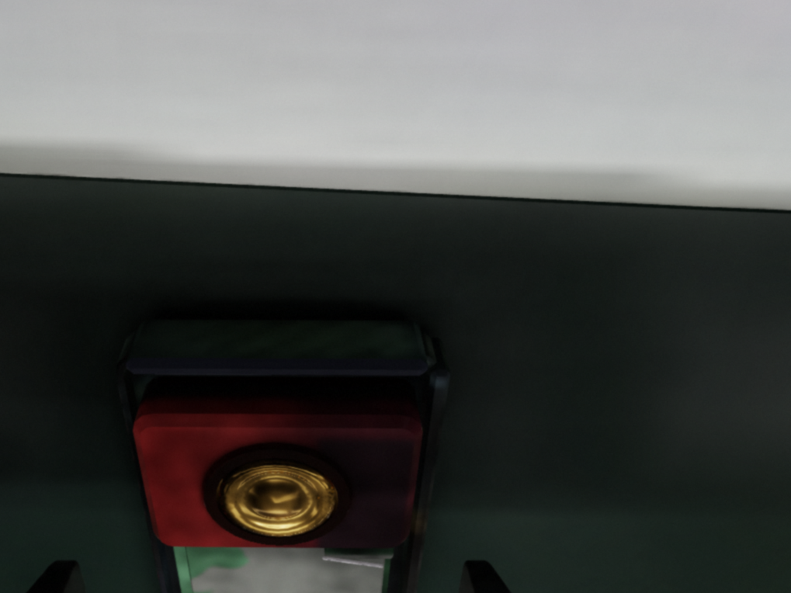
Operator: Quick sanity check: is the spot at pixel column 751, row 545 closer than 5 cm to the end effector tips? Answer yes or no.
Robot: no
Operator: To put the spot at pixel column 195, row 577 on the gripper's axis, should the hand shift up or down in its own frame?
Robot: down
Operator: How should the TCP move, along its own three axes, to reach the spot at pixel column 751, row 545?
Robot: right 10.6 cm, down 2.2 cm, forward 2.2 cm
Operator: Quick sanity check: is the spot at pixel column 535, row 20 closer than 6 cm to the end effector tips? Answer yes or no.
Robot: no
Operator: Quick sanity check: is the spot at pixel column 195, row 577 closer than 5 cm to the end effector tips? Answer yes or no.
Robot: yes
